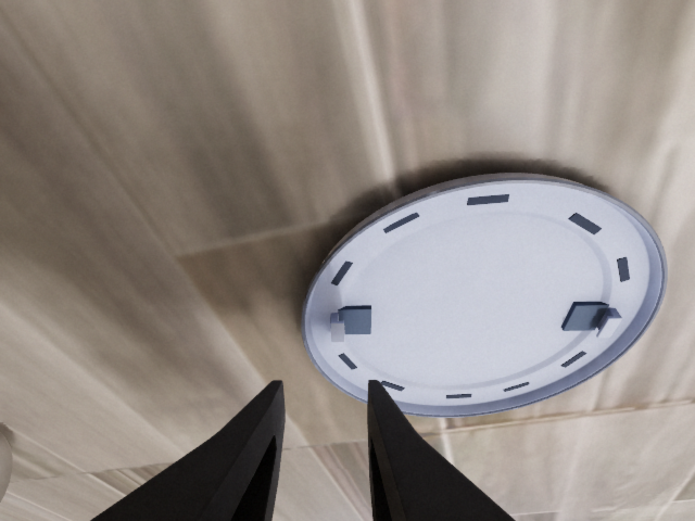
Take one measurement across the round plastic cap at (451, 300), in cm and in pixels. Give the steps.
True span ≈ 11.1 cm
Opposite edges: (300, 331), (666, 258)
Apparent span = √((666 − 300)² + (331 − 258)²) = 373 px
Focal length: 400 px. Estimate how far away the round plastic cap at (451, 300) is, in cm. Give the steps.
Distance from the camera = focal length × true span ÷ apparent span = 400 × 11.1 ÷ 373 = 11.9 cm
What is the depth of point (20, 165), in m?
0.101
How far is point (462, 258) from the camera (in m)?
0.118
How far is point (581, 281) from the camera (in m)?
0.124
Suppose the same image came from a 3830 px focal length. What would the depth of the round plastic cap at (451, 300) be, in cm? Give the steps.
Distance from the camera = focal length × true span ÷ apparent span = 3830 × 11.1 ÷ 373 = 114.0 cm
